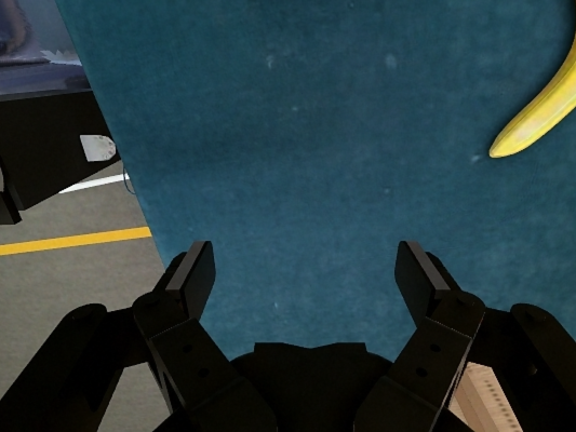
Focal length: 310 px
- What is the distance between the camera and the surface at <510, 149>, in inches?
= 14.2
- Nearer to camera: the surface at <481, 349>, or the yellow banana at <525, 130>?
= surface at <481, 349>
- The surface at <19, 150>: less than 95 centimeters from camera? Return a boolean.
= true
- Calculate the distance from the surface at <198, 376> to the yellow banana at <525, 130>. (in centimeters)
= 42.4
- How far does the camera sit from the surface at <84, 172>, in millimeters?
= 573
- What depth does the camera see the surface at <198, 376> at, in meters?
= 0.072
